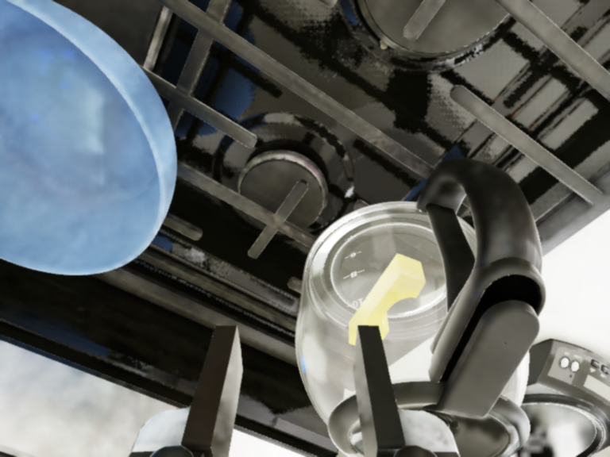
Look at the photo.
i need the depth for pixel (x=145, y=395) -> 31.2 cm.
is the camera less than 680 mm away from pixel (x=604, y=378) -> Yes.
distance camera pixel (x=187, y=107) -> 25.0 cm.
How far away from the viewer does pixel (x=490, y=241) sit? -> 16.2 cm.
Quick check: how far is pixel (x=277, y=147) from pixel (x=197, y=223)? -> 12.5 cm.
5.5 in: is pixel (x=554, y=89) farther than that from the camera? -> Yes.
